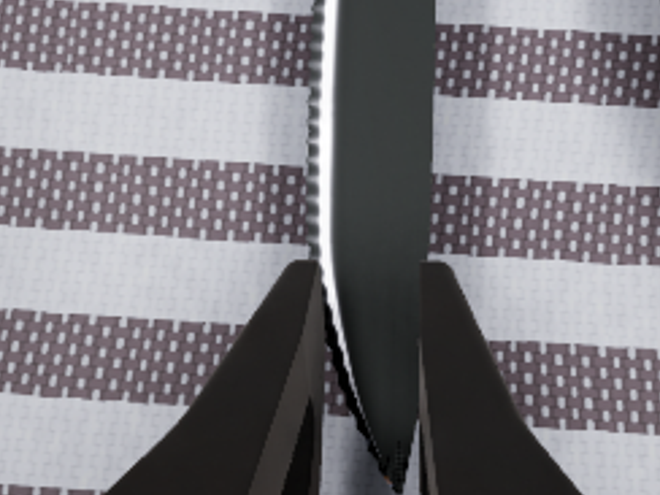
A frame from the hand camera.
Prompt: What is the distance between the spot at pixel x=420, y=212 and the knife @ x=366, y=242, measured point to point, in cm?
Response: 0.7 cm

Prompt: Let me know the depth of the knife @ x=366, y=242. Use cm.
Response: 12.7 cm

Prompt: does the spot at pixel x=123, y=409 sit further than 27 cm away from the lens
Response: No

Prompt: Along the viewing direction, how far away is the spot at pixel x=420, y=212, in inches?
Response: 5.0 in

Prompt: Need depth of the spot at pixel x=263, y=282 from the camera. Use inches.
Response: 5.9 in

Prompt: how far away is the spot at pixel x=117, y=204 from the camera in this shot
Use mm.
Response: 153 mm

